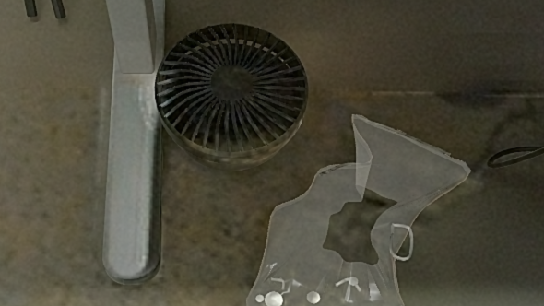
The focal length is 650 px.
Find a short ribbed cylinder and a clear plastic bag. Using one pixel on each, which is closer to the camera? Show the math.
Short ribbed cylinder: pixel (227, 90), depth ≈ 86.2 cm
Clear plastic bag: pixel (365, 299), depth ≈ 77.2 cm
Compare the depths: 77.2 < 86.2
Closer: clear plastic bag
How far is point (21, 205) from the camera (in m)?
0.88
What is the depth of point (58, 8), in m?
1.00
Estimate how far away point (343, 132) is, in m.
0.94
